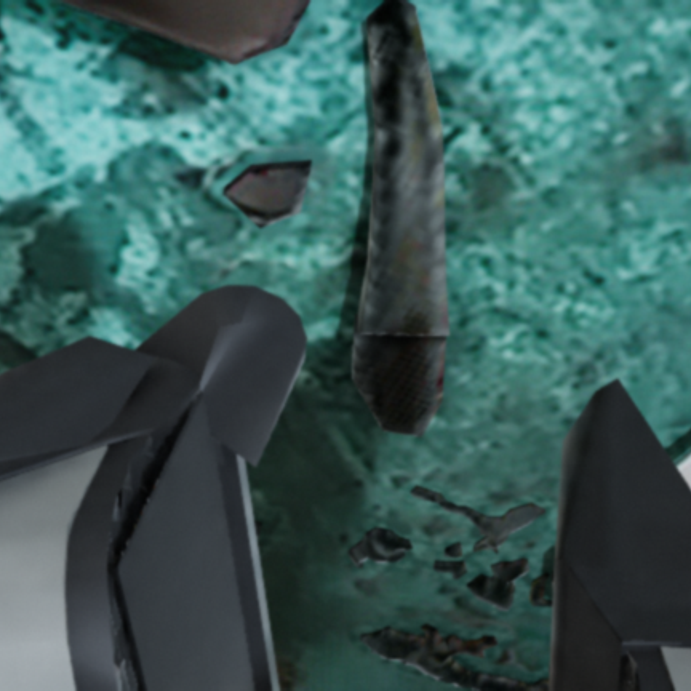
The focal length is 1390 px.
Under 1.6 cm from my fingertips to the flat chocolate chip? no
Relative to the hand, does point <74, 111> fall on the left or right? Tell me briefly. Left.
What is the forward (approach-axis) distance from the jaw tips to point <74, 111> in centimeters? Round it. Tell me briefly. 4 cm along the approach axis.
